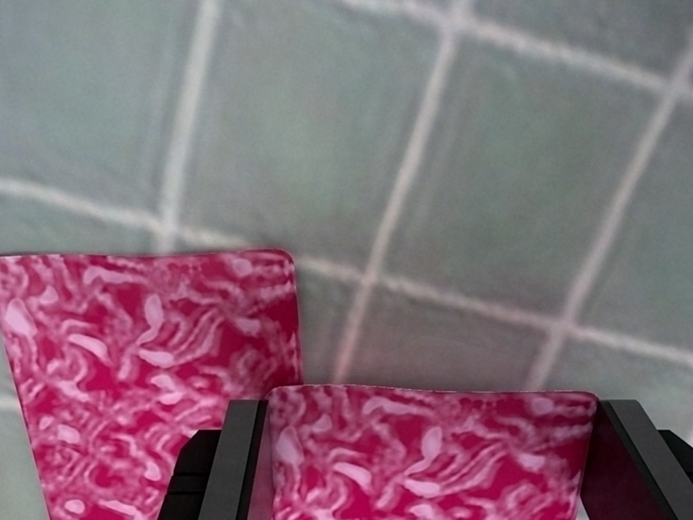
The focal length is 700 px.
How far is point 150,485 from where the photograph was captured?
5.90 inches

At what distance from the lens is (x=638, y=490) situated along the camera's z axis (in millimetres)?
102

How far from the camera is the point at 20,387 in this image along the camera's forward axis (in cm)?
13.9

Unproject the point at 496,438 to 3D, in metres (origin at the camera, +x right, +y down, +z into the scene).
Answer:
(0.026, 0.031, 0.122)

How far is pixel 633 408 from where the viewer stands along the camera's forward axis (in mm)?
116

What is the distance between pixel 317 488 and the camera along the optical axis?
12.7 centimetres

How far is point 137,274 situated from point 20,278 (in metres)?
0.022

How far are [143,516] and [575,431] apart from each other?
0.095 metres

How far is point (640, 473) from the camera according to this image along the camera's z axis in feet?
0.332

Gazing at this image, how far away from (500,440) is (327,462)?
31mm

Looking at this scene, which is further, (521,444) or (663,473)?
(521,444)

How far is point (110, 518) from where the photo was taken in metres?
0.153

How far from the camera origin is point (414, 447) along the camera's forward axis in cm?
12.3

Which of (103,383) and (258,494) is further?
(103,383)

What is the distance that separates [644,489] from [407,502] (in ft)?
0.144

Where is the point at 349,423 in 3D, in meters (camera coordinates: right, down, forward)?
(0.001, 0.029, 0.122)

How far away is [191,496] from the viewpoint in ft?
0.336

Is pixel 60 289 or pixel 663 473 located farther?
pixel 60 289

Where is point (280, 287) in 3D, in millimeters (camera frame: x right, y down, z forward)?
(-12, 5, 130)

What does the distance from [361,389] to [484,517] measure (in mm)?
37

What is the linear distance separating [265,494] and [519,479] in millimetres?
46
